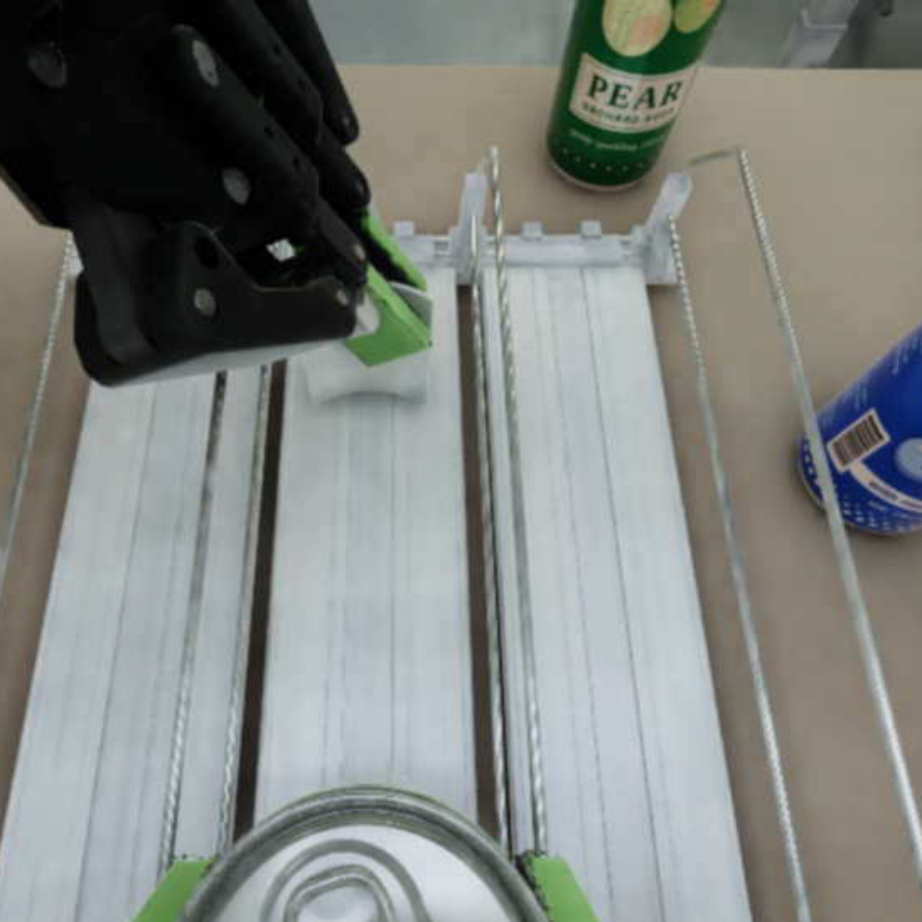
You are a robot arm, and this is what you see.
Compute the x-y correction (gripper frame, no approach) needed to point the gripper at the green soda can at x=616, y=58.
[A] 8.3 cm right, 24.1 cm down
[B] 8.3 cm right, 24.1 cm up
[C] 8.3 cm left, 24.1 cm down
[D] 8.3 cm left, 24.1 cm up
[B]

how far ahead of the gripper tips is the green soda can at x=616, y=58 along its axis
[A] 26.2 cm
[B] 40.3 cm
[C] 17.0 cm
[D] 11.1 cm
[D]

